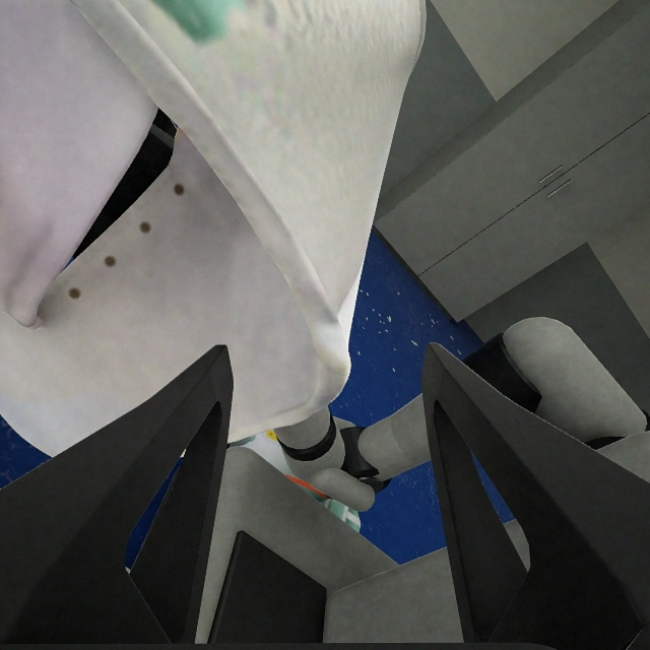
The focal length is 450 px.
**Question:** In which lateral direction, left or right, does pixel (54, 141) sit relative to the gripper?
**Answer:** left

**Question:** In which lateral direction, left or right, does pixel (90, 368) sit relative to the gripper?
**Answer:** left

**Question:** how far ahead of the gripper tips is pixel (54, 141) along its axis
[cm]
**Answer:** 1.1 cm

**Question:** I want to know the distance between the gripper fingertips and pixel (353, 226). [cm]
**Answer:** 3.6 cm

**Question:** i need the depth for pixel (90, 368)
[cm]
**Answer:** 20.2 cm

